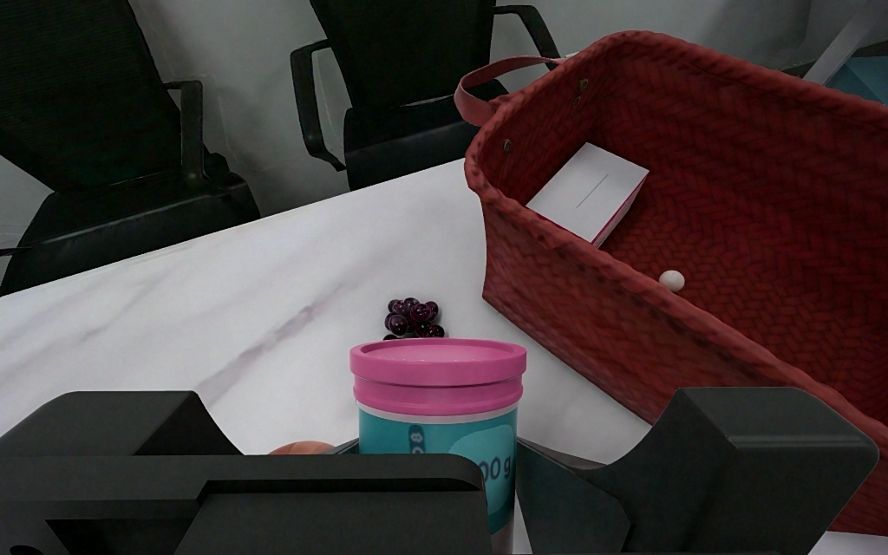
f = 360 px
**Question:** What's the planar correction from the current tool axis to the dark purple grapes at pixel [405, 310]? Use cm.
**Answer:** Go 3.2 cm to the left and 6.2 cm down.

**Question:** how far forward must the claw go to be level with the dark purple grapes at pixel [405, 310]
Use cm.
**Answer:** Estimated 21.6 cm.

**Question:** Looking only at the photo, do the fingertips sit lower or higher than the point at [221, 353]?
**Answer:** In the photo, the fingertips appear lower than the point at [221, 353].

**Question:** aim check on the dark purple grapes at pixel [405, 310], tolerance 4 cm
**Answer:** No.

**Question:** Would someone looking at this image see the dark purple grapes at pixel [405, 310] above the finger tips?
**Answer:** Yes.

